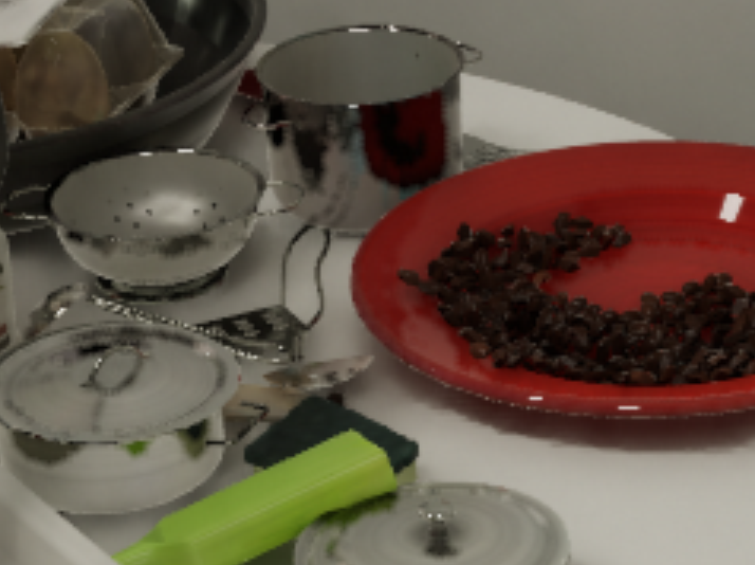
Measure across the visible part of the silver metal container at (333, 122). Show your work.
Actual size ≈ 9.8 cm
Edge pixels: (249, 108), (462, 144)
Size in the image = √((462 − 249)² + (144 − 108)²) = 216 px
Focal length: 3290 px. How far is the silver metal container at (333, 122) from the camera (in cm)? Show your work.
Distance = focal length × actual size ÷ size in the image = 3290 × 9.8 ÷ 216 = 149.3 cm
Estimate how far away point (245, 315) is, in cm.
141.7
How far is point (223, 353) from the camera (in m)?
1.315
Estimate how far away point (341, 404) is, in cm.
135.3
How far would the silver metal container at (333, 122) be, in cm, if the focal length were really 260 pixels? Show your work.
Distance = focal length × actual size ÷ size in the image = 260 × 9.8 ÷ 216 = 11.8 cm
